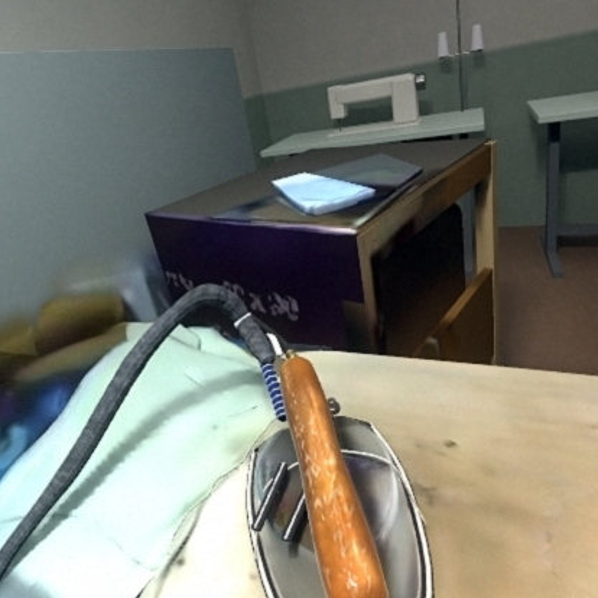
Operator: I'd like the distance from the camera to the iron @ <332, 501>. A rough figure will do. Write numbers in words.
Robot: twenty-eight centimetres
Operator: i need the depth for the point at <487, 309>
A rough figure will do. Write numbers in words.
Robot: one hundred fourteen centimetres
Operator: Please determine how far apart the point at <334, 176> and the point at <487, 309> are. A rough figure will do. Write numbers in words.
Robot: fifty-four centimetres
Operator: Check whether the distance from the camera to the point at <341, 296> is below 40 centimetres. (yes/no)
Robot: no
